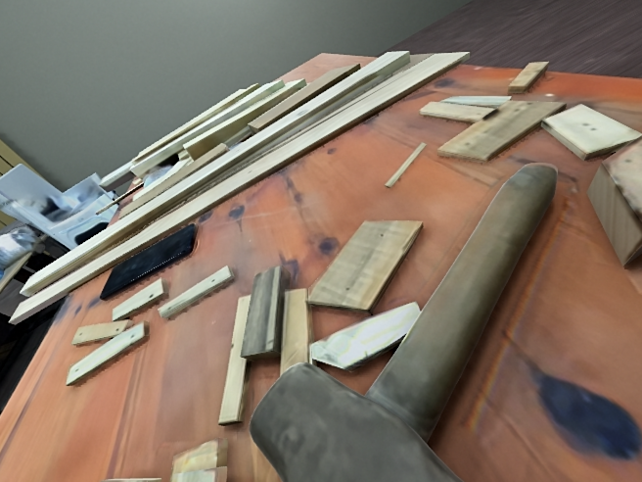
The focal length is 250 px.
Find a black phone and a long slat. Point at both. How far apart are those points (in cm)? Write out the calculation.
Black phone: pixel (168, 250), depth ≈ 37.0 cm
Long slat: pixel (65, 285), depth ≈ 43.1 cm
Offset in the image plane ≈ 22.2 cm
Depth offset = 43.1 - 37.0 = 6.1 cm
Total distance = sqrt(offset in the image plane^2 + depth offset^2) = sqrt(22.2^2 + 6.1^2) = 23.0 cm
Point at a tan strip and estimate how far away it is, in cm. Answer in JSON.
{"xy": [302, 329], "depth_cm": 19.7}
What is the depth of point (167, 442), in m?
0.19
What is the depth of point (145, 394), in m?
0.23
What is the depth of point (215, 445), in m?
0.17
